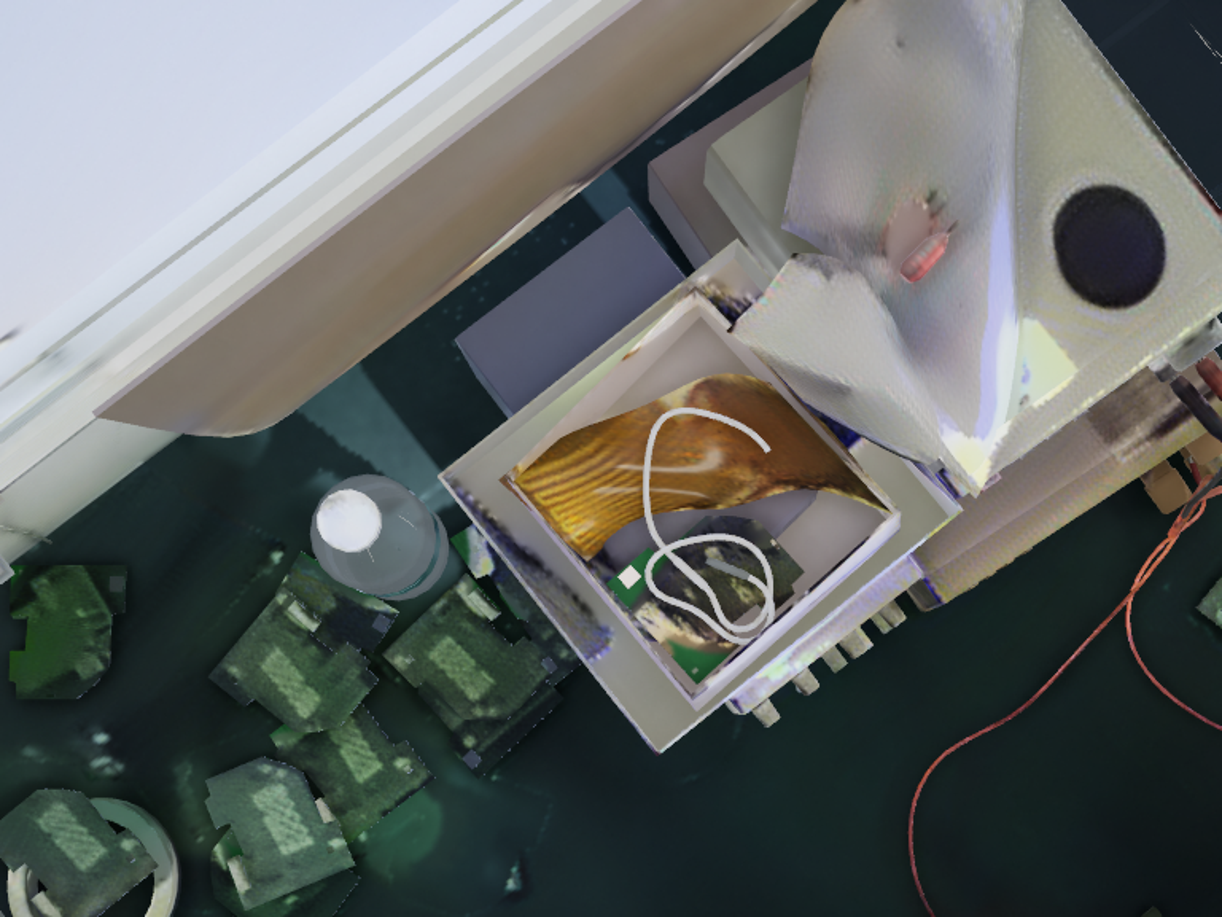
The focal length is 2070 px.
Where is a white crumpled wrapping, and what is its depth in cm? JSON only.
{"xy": [936, 384], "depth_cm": 105.9}
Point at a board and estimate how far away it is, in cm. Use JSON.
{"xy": [339, 610], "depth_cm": 124.6}
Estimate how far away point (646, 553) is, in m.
1.074
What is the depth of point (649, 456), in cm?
107.7
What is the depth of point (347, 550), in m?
1.046
